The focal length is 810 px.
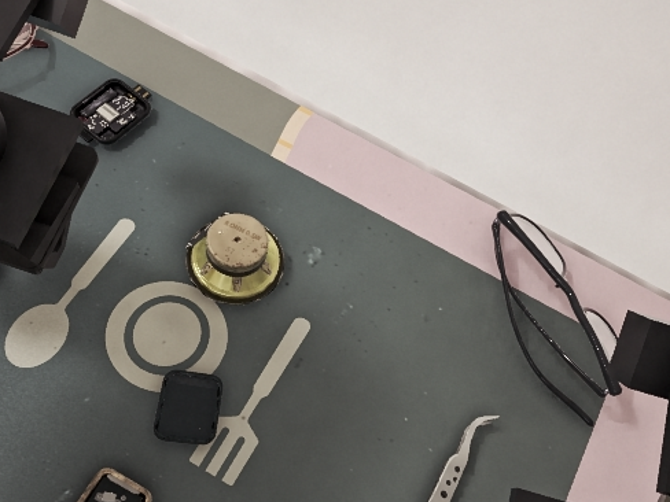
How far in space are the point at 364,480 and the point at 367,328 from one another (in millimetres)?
91

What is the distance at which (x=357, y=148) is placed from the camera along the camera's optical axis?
0.552 meters

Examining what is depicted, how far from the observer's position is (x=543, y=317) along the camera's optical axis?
513mm

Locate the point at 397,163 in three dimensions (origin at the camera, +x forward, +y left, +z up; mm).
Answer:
(551, -42, 59)

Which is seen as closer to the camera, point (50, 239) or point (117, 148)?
point (50, 239)

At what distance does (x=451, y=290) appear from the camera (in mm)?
512

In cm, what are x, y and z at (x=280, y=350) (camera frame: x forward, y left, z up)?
(47.5, 3.2, -5.8)

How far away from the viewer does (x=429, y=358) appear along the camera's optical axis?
0.487 metres

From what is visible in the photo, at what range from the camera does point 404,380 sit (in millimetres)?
478

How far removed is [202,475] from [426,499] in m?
0.124

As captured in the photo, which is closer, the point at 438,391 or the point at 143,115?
the point at 438,391

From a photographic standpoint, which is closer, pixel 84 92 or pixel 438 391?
pixel 438 391

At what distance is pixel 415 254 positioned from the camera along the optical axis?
20.47 inches

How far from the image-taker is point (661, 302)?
0.532 metres

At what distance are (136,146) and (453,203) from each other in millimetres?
211

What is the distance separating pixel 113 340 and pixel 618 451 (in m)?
0.301

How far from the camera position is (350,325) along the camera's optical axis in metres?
0.490
